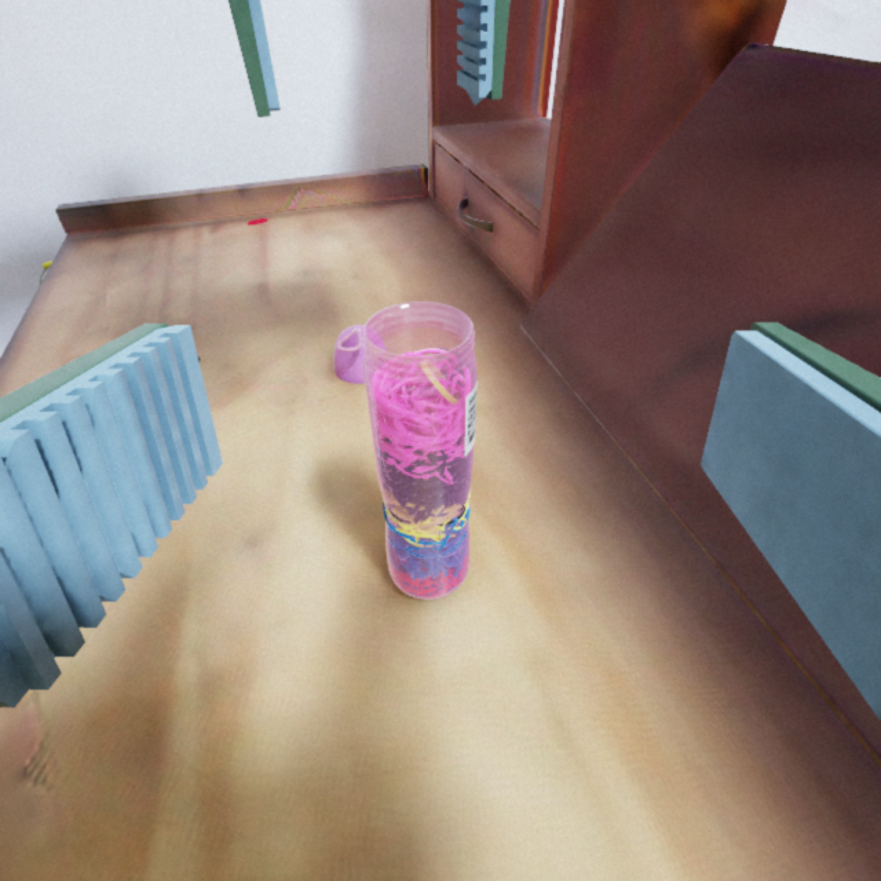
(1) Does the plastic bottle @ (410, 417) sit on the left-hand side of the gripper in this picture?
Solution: yes
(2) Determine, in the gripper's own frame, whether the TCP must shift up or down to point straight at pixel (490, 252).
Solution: down
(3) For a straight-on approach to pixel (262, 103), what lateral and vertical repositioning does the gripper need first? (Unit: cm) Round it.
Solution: left 6 cm and up 4 cm
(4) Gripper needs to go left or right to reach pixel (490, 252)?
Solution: right
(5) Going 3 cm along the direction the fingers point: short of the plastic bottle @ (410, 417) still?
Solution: yes
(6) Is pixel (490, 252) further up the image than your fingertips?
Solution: yes
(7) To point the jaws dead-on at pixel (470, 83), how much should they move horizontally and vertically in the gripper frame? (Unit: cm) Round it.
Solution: right 0 cm and up 5 cm
